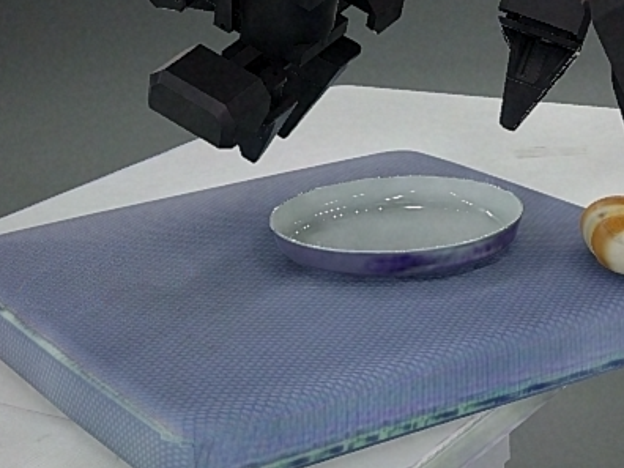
- The spot at pixel <426, 374> and the spot at pixel <342, 205>: distance? Use m. No need to be exact. Just the number.
= 0.3
- Camera-to-spot at pixel <471, 339> range? Use m. No need to be exact. Just the number.
= 1.1
- Which is further into the scene, the spot at pixel <342, 205> or the spot at pixel <11, 410>?
= spot at pixel <342, 205>
- Does the spot at pixel <426, 374> lie farther from the camera than the spot at pixel <245, 262>?
= no
- Can you tell how far the plate at <378, 243> is from the camera? Use m. No need to be exact. Just the number.
= 1.2
- How far into the scene is the spot at pixel <169, 289>, counting from the camera? Use m. No need to be exact. Just the number.
= 1.2
- Camera distance of the spot at pixel <404, 207>? Use m. No need to be exact. Just the number.
= 1.3
- Distance from the spot at pixel <11, 410> to the spot at pixel <404, 207>? Use m. No need to be exact. Just the number.
= 0.3
